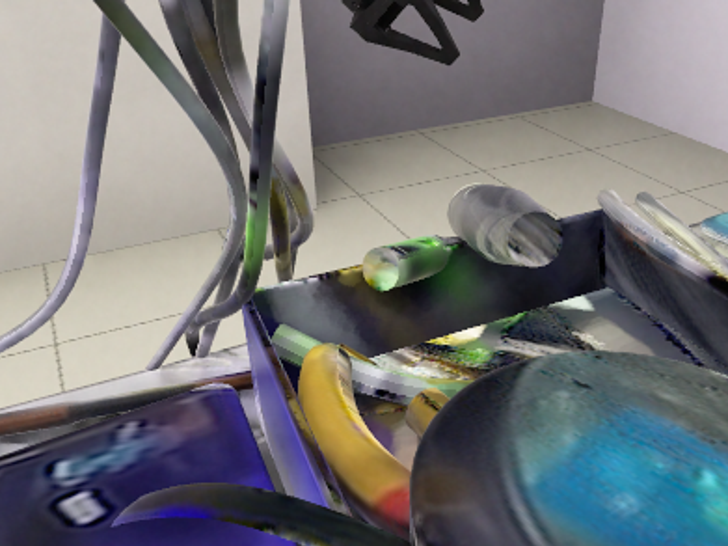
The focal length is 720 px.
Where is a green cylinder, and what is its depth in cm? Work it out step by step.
Position in the image: (390, 258)
Endpoints: (408, 240), (418, 279)
Size in the image = √((418 − 408)² + (279 − 240)²) = 40 px
True size ≈ 1.1 cm
Distance from the camera = focal length × true size ÷ size in the image = 720 × 1.1 ÷ 40 = 19.8 cm
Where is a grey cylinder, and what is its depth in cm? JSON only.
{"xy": [518, 222], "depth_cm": 15.2}
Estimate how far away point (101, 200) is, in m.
1.895
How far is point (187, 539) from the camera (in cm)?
14.0
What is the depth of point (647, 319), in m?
0.208
